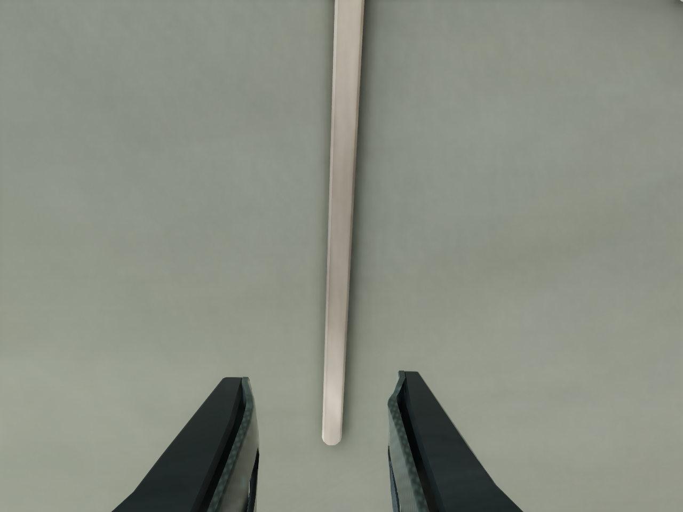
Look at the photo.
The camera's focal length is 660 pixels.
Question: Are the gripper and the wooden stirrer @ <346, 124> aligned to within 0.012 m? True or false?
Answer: false

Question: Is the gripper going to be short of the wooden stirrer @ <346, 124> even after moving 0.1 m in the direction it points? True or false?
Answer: false

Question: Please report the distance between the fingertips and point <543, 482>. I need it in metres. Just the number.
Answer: 0.135

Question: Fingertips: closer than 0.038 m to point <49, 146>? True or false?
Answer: false

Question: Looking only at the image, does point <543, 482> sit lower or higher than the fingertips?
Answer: lower

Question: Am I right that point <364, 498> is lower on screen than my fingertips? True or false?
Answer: true

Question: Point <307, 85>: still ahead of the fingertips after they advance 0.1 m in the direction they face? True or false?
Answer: false

